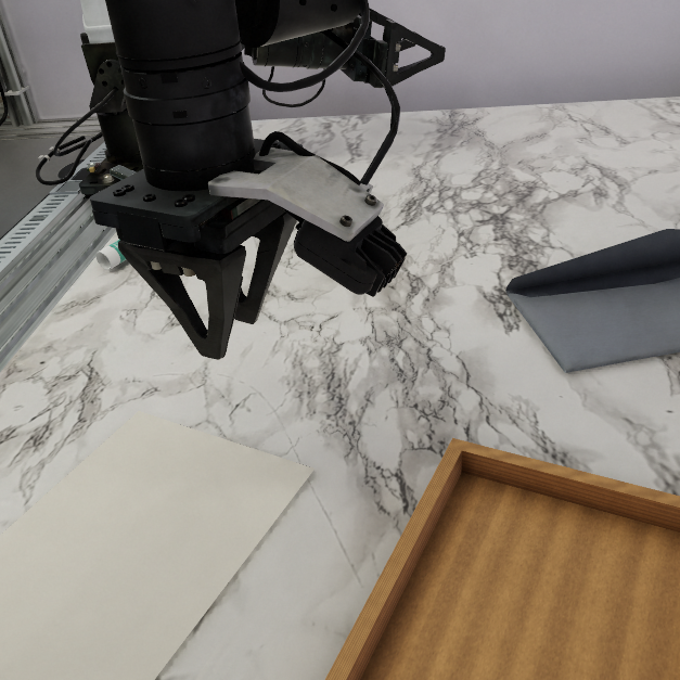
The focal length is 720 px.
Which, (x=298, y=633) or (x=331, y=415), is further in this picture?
(x=331, y=415)

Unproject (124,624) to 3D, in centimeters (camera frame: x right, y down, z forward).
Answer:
(-10.7, 14.0, 35.6)

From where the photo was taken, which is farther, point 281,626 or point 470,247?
point 470,247

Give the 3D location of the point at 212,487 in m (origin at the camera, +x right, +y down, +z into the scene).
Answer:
(-0.076, 0.088, 0.429)

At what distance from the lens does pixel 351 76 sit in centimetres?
80.3

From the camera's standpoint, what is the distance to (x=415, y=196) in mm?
757

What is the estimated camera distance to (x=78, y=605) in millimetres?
368

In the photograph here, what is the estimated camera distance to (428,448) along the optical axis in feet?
1.454

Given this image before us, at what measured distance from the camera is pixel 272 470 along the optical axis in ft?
1.432

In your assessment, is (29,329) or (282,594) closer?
(282,594)

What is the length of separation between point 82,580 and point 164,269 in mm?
169

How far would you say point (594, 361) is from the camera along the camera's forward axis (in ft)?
1.618

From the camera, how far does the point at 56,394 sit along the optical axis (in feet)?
1.716

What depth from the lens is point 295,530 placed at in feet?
1.307

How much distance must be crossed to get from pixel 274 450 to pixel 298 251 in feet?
0.512

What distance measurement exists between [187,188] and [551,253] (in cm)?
38.4

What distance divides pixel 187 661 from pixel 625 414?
29.4 centimetres
